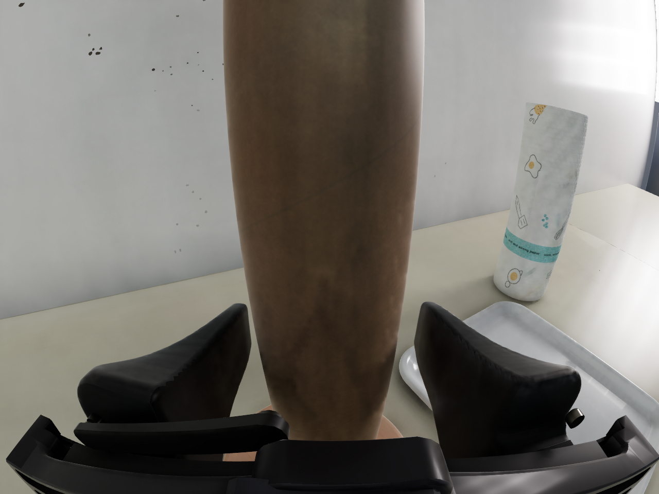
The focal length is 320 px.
What's the along-axis gap between the gripper tips and the white paper towel roll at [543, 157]? -> Approx. 20 cm.
How would the gripper need to translate, in its own coordinates, for its tips to touch the point at [526, 103]? -> Right: 23 cm / up: 13 cm / forward: 23 cm.
In the wrist cam view, is the white paper towel roll up or down from where the gripper points, and by how much? -> Up: 7 cm.
how much further does the gripper need to advance to be level with the point at [234, 291] -> Approx. 24 cm.
